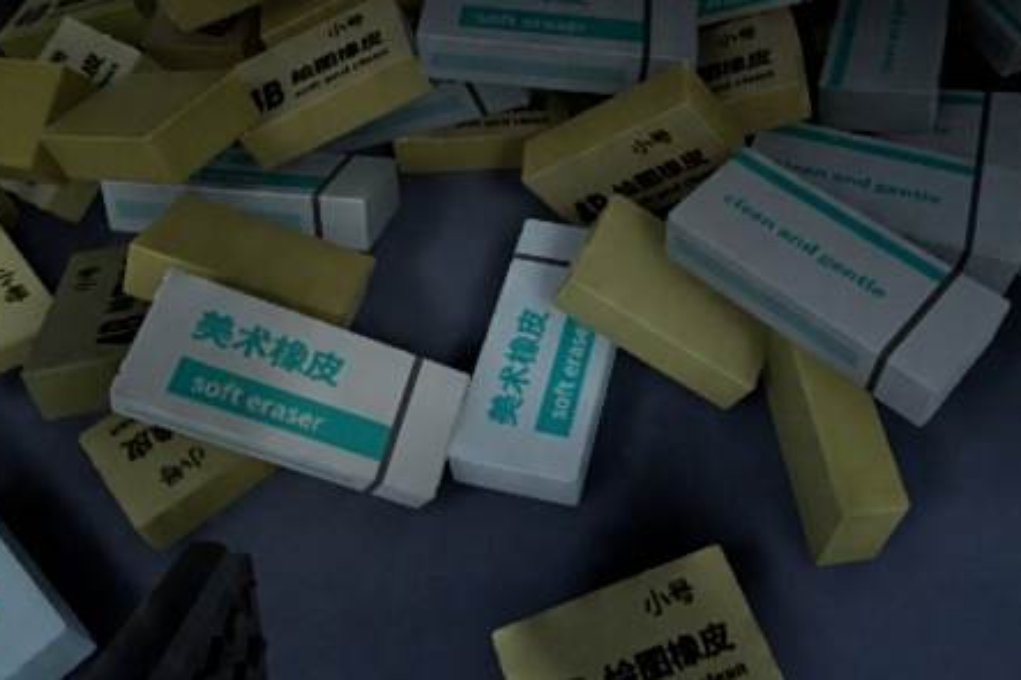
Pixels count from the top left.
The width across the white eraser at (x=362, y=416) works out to 2.3cm.
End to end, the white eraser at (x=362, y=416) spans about 5.1cm.
